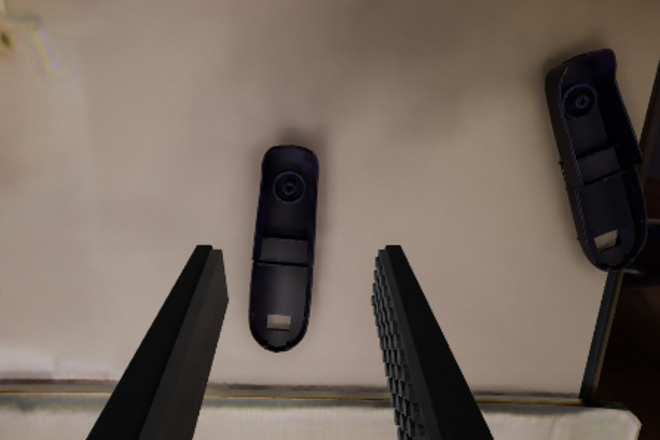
Where's point (349, 256) relative to the claw, left or right?
right
Check whether point (222, 225) sits less than 100 millimeters away from the jaw tips. Answer yes or no.
yes
Tell me whether point (586, 251) sits left of the fingers. Answer yes or no.
no
